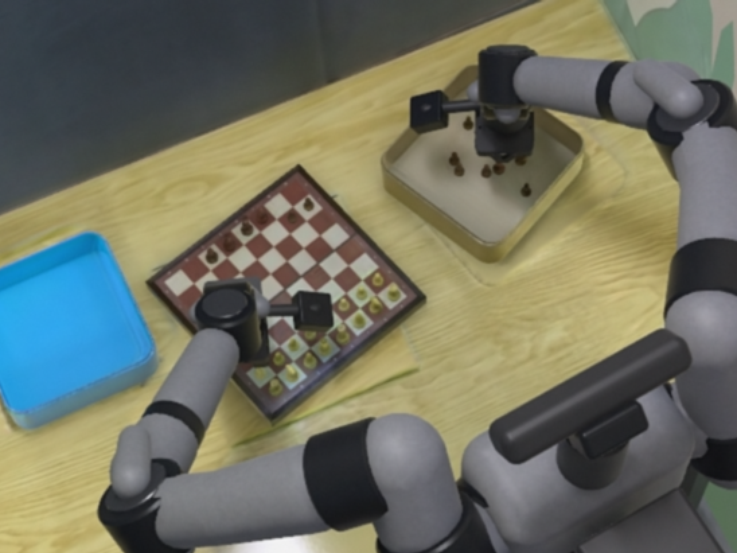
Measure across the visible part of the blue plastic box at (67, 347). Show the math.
Real size ~ 19.6 cm
Edge pixels: (28, 255), (92, 403)
Apparent size = sqrt((92 - 28)**2 + (403 - 255)**2) = 161 px
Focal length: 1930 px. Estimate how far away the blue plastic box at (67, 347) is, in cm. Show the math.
Depth = focal length * real size / apparent size = 1930 * 19.6 / 161 = 235.0 cm
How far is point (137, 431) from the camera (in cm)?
182.6
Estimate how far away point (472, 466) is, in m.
1.71
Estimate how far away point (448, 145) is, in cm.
237.7
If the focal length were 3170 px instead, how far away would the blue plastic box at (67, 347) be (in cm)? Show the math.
Depth = focal length * real size / apparent size = 3170 * 19.6 / 161 = 385.9 cm
